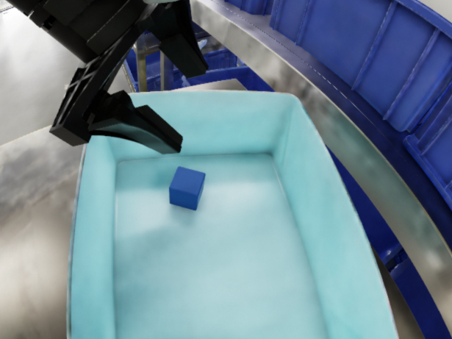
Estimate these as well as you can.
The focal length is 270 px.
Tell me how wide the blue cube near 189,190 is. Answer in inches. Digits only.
1.6
